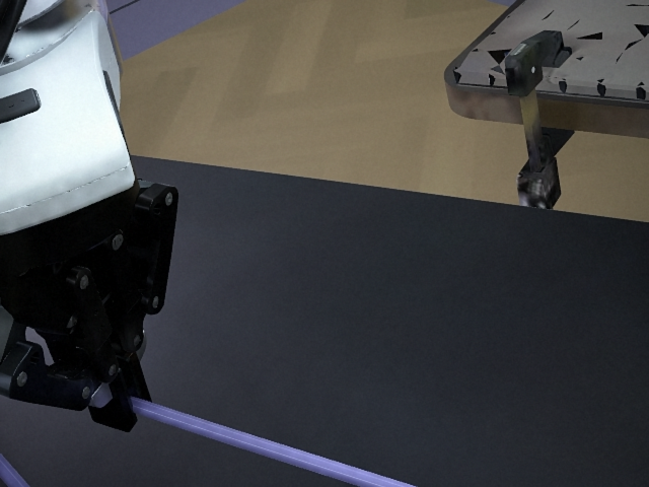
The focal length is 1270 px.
> Camera distance of the purple hanger at 140,409?
0.579 m
> Camera distance of the spot at 157,285?
0.572 m
> Check whether the distance from the camera to the spot at 15,339 is below 0.25 m.
No
> Give me the depth of the spot at 552,439.
0.670 m
> Checking: how far is the spot at 173,269 from my camera right now?
0.897 m
> Camera-to-spot at 94,166 range?
0.401 m
> From this vantage point, how far off is the spot at 391,267?
0.837 m
> Compute the depth of the spot at 205,375 in camera coordinates.
0.785 m
